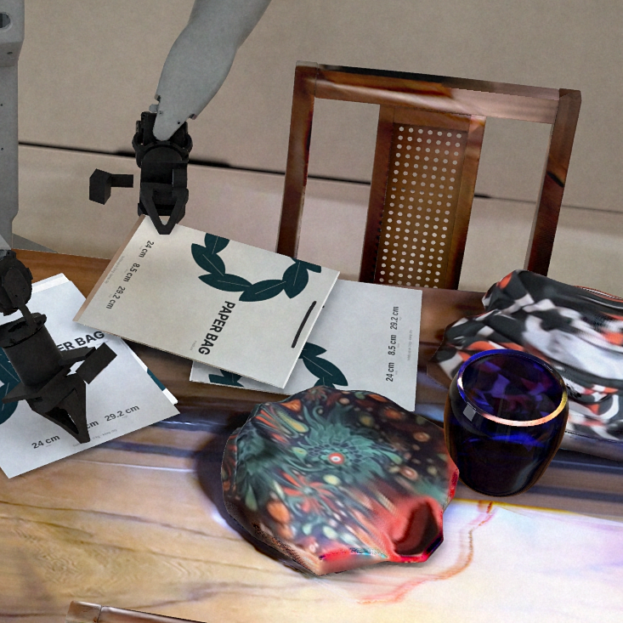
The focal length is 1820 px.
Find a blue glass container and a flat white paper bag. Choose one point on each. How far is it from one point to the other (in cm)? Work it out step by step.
Blue glass container: at (488, 434), depth ≈ 213.3 cm
Flat white paper bag: at (263, 319), depth ≈ 240.1 cm
Offset in the image plane ≈ 28.4 cm
Depth offset = 240.1 − 213.3 = 26.8 cm
Distance = √(offset in the image plane² + depth offset²) = √(28.4² + 26.8²) = 39.0 cm
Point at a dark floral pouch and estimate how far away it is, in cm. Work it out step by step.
Pixel: (336, 463)
Edges: (222, 493), (453, 462)
Size in pixels = √((453 − 222)² + (493 − 462)²) = 233 px
Physical size ≈ 28.7 cm
Distance from the camera = focal length × physical size / size in pixels = 1820 × 28.7 / 233 = 224.2 cm
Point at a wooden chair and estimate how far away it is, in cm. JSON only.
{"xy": [418, 96], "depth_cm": 242.8}
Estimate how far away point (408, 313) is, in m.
2.471
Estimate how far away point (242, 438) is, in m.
2.174
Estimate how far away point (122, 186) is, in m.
2.601
